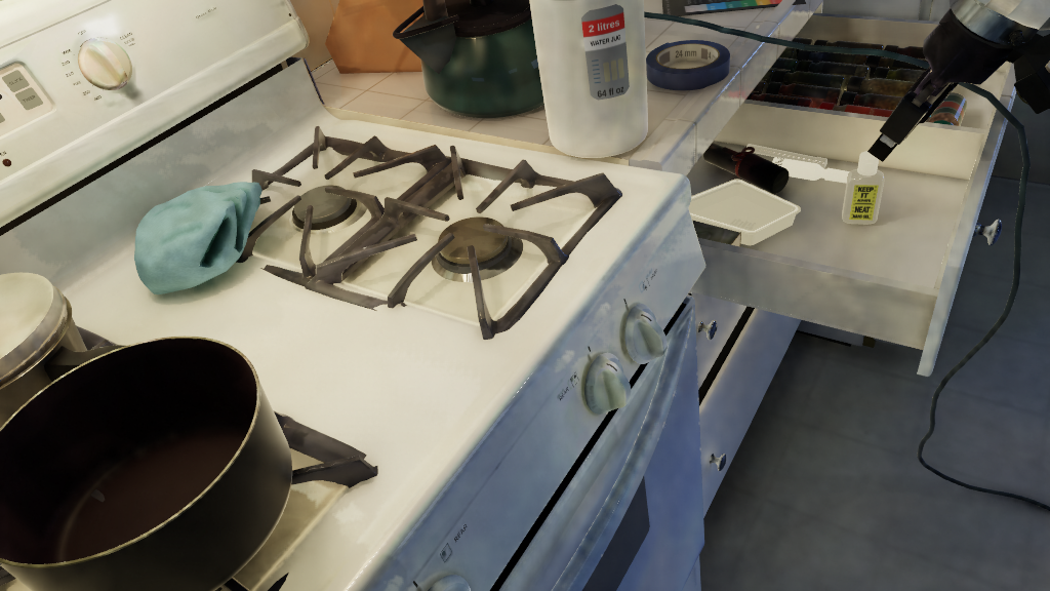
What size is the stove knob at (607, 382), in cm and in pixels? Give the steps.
Actual size ≈ 3.9 cm
Edges: (584, 390), (625, 376)
Size in the image = sqrt((625 - 584)^2 + (390 - 376)^2) = 43 px
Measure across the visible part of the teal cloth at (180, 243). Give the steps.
Actual size ≈ 13.3 cm
Edges: (135, 264), (258, 208)
Size in the image = sqrt((258 - 135)^2 + (264 - 208)^2) = 135 px
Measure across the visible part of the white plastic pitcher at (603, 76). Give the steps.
Actual size ≈ 11.6 cm
Edges: (540, 79), (646, 75)
Size in the image = sqrt((646 - 540)^2 + (79 - 75)^2) = 106 px
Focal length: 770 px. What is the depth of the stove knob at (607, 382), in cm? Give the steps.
Distance from the camera = focal length * actual size / size in the image = 770 * 3.9 / 43 = 69.8 cm
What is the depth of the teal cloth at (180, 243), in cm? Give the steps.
Distance from the camera = focal length * actual size / size in the image = 770 * 13.3 / 135 = 75.9 cm
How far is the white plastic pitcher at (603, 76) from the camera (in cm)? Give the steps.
Distance from the camera = focal length * actual size / size in the image = 770 * 11.6 / 106 = 84.3 cm
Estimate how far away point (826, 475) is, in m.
1.579
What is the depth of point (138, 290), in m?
0.824
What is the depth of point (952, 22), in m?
0.772
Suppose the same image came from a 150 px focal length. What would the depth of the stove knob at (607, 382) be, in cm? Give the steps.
Distance from the camera = focal length * actual size / size in the image = 150 * 3.9 / 43 = 13.6 cm
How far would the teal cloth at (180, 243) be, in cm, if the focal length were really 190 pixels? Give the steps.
Distance from the camera = focal length * actual size / size in the image = 190 * 13.3 / 135 = 18.7 cm
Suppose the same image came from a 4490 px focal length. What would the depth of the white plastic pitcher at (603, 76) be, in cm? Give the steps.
Distance from the camera = focal length * actual size / size in the image = 4490 * 11.6 / 106 = 491.4 cm
